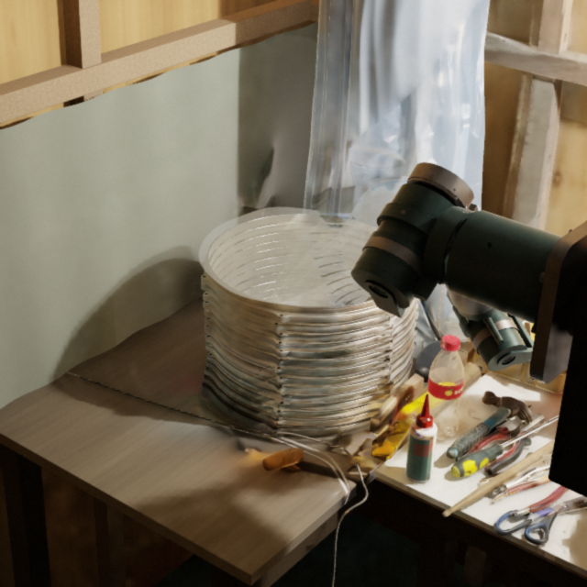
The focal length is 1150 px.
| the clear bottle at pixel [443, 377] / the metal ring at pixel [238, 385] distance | 0.35m |
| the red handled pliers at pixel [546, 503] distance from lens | 1.79m |
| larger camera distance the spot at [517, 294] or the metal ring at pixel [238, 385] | the metal ring at pixel [238, 385] |
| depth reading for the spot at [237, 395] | 1.98m |
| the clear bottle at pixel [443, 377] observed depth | 1.88m |
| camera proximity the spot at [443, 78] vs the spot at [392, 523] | the spot at [443, 78] |
